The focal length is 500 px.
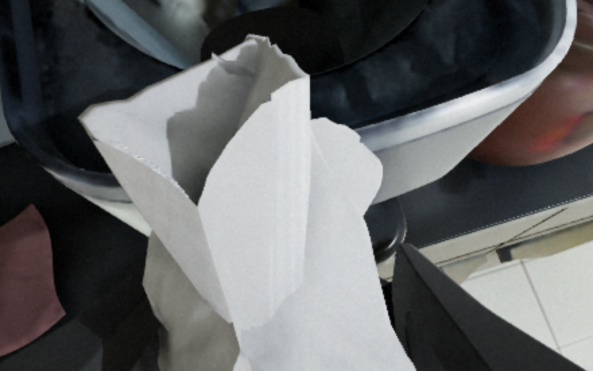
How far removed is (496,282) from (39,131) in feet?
4.006

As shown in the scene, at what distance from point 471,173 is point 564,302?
3.218 feet

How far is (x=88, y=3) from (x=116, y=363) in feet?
0.327

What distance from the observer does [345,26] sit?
212 mm

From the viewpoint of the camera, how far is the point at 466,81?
126 mm

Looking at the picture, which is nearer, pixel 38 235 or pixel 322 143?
pixel 322 143

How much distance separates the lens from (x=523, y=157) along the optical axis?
34.2cm

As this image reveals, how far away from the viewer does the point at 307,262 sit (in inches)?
2.35

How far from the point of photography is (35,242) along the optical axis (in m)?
0.354

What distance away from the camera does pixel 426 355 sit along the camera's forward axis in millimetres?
100

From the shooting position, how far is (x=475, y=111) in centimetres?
11.7

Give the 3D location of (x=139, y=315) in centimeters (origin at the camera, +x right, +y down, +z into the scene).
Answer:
(-2.5, 2.0, 8.3)

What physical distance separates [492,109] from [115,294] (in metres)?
0.094

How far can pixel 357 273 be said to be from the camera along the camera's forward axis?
0.209ft

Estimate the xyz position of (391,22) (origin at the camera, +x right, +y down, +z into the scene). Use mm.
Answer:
(33, -56, 167)

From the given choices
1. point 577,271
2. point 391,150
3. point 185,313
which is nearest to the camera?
point 185,313

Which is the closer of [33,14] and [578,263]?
[33,14]
